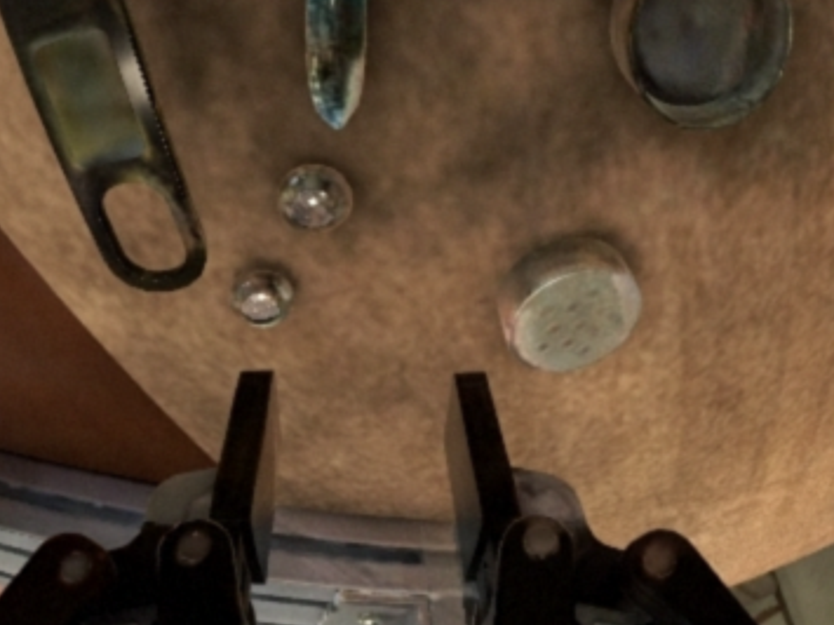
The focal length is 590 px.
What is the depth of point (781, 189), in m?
0.140
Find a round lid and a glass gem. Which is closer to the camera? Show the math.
Round lid: pixel (710, 76), depth: about 11.6 cm
Glass gem: pixel (266, 292), depth: about 15.6 cm
Compare the depths: 11.6 < 15.6
Answer: round lid
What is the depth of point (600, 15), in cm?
11.2
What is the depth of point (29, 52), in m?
0.081
